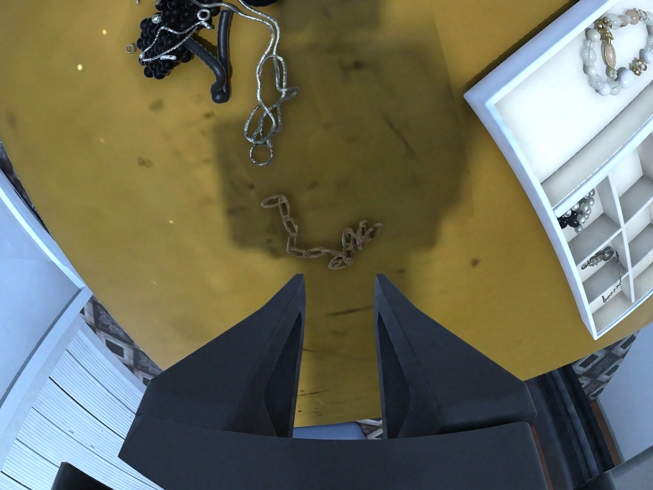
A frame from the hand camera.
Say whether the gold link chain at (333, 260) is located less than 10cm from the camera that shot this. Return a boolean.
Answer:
False
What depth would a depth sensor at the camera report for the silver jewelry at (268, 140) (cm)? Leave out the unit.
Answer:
13.4
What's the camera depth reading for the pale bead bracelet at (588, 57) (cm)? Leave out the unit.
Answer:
9.2
